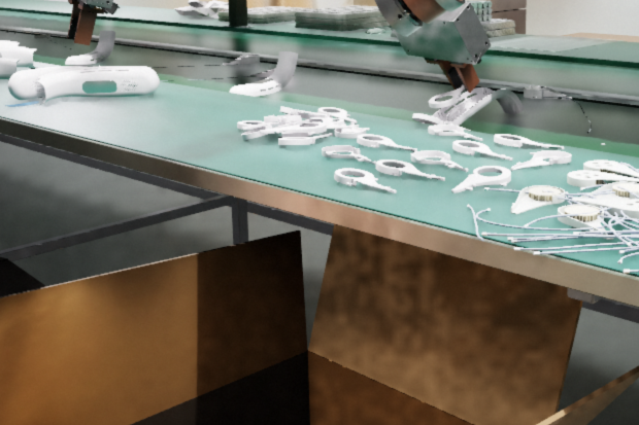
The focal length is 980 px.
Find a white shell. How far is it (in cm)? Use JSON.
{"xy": [145, 80], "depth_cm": 174.1}
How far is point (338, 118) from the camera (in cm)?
146.5
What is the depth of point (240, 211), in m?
3.23
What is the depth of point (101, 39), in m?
2.46
